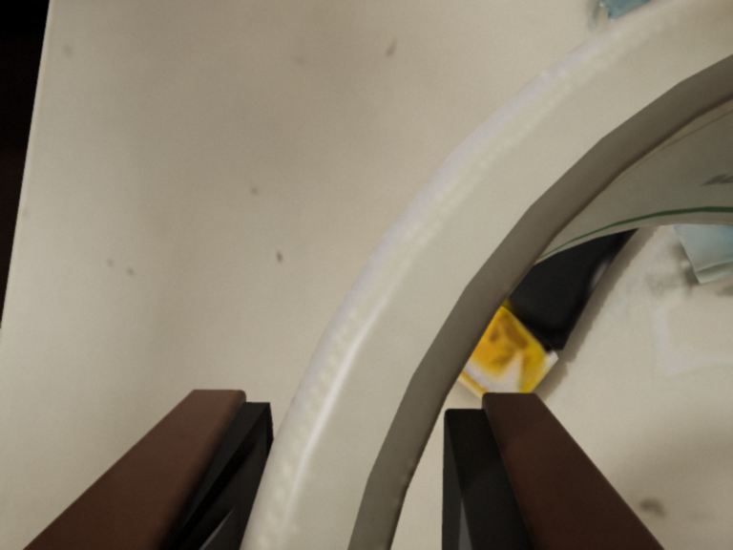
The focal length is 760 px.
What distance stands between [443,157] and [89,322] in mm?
138

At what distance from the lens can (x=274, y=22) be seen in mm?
287

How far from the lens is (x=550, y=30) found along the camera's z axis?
290 millimetres

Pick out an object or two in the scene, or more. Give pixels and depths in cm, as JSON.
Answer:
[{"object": "tape roll", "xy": [414, 303], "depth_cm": 3.8}]

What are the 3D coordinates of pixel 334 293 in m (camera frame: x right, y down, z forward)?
(-0.011, 0.007, 0.269)

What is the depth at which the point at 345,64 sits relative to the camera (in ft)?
0.935

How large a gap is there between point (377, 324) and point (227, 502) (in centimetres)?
1.4

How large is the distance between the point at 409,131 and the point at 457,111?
20 mm

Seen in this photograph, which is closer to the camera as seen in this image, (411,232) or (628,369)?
(411,232)

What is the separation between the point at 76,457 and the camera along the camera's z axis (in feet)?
0.839

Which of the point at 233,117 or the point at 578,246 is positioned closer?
the point at 578,246

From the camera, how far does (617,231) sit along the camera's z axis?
8.7 centimetres

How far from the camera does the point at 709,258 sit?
24.5 centimetres

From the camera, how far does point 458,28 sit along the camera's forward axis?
289 mm

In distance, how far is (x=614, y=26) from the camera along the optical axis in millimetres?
41

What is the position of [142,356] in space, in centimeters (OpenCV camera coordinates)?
(-7.7, 2.8, 26.3)

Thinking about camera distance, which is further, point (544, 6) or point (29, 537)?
point (544, 6)
